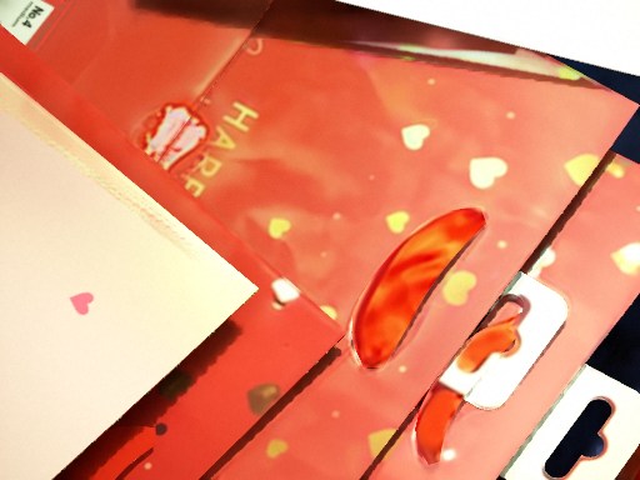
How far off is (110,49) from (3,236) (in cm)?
9.6

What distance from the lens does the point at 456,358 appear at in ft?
2.274

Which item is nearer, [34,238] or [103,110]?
[34,238]

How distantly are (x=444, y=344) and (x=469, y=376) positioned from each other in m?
0.014

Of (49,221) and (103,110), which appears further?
(103,110)

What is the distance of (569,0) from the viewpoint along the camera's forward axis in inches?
29.13

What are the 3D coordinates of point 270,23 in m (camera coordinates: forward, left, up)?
(0.754, 0.018, 0.078)

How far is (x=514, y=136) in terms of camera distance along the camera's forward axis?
72.5 cm

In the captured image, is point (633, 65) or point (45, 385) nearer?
point (45, 385)

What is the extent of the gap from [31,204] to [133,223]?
3.5 centimetres

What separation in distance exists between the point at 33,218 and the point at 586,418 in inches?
8.25

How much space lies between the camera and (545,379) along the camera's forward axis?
693mm

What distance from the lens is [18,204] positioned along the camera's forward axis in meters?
0.696

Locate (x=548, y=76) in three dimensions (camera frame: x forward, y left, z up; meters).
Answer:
(0.733, -0.080, 0.057)

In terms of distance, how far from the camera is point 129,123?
0.739 metres

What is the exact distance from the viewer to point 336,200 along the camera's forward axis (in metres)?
0.720

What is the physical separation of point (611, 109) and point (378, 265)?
0.326 feet

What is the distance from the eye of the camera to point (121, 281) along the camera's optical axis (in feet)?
2.236

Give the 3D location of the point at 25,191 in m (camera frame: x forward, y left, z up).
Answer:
(0.698, 0.098, 0.016)

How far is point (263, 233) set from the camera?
2.355ft

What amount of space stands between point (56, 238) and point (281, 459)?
0.104 meters
